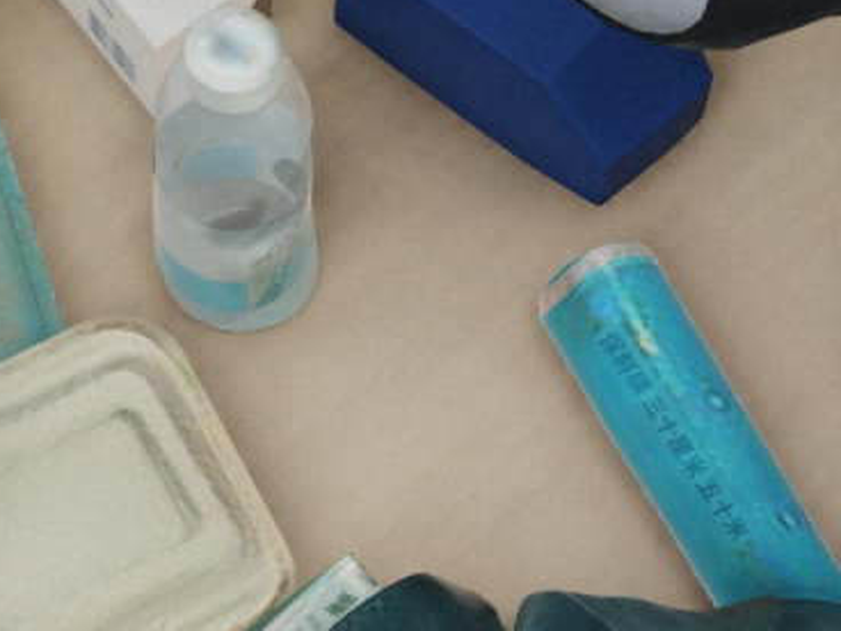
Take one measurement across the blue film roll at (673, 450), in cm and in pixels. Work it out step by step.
Real size ≈ 4.5 cm
Opposite edges: (633, 475), (744, 408)
Size in the image = √((744 - 633)² + (475 - 408)²) = 130 px
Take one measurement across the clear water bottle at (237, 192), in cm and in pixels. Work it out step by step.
Real size ≈ 5.4 cm
Opposite edges: (153, 192), (310, 192)
Size in the image = 310 - 153 = 157 px
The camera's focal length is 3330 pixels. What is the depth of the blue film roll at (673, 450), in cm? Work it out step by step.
Distance = focal length × real size / size in the image = 3330 × 4.5 / 130 = 115.3 cm
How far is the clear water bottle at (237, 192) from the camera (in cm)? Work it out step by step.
Distance = focal length × real size / size in the image = 3330 × 5.4 / 157 = 114.5 cm
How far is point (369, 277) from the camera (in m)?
1.23
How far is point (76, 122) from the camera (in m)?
1.27
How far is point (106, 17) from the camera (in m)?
1.25
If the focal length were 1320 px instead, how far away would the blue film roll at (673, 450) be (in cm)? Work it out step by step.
Distance = focal length × real size / size in the image = 1320 × 4.5 / 130 = 45.7 cm
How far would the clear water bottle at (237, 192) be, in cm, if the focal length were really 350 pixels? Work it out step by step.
Distance = focal length × real size / size in the image = 350 × 5.4 / 157 = 12.0 cm
